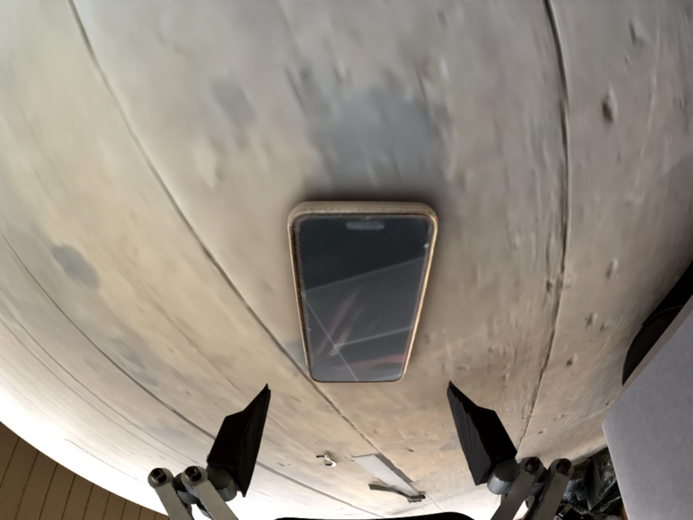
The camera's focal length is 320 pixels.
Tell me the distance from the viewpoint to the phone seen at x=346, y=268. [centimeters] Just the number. 17.1
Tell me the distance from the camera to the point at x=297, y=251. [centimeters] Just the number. 16.5
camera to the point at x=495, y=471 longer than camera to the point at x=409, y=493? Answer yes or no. no
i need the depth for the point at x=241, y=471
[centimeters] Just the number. 9.4
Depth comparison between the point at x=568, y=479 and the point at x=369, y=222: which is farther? point at x=369, y=222
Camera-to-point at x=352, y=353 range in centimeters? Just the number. 21.7
